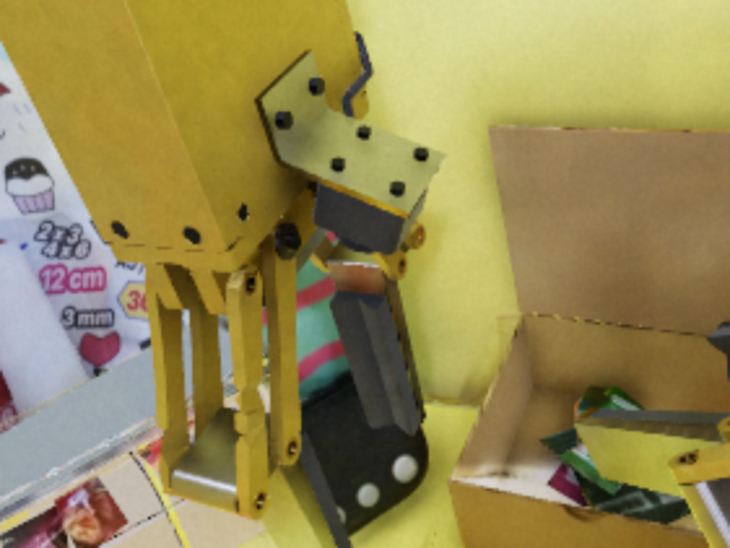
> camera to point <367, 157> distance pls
19.4 centimetres
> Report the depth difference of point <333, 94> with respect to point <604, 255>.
-13.3 centimetres
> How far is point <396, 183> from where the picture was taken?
18.6 centimetres
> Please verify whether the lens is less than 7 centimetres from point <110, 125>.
no
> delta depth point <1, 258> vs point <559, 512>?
8.0 centimetres
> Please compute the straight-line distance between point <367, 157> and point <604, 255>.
18.5 centimetres
